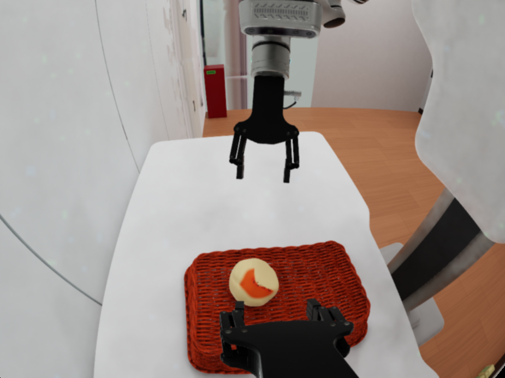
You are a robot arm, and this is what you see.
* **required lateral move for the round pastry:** Left
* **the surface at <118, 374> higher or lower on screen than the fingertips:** Lower
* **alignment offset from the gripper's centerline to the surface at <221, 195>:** 8.4 cm to the left and 14.8 cm up
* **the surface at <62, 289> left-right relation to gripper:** Left
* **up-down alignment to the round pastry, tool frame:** 1.9 cm up
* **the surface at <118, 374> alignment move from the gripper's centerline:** 23.1 cm to the left and 18.5 cm down
